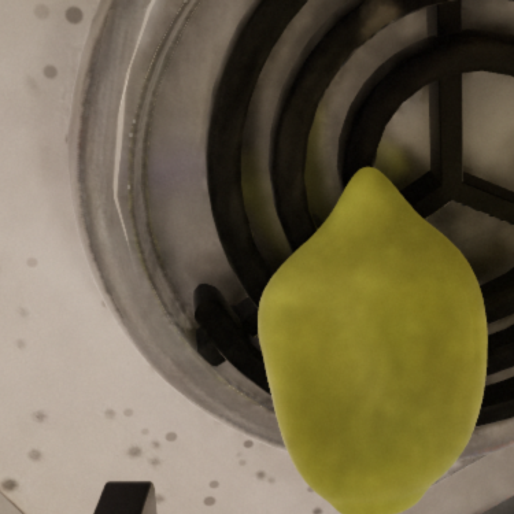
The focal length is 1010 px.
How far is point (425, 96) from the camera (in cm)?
17.9
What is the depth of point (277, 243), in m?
0.19
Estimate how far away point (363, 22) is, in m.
0.16
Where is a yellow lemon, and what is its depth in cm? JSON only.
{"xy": [357, 341], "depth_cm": 15.1}
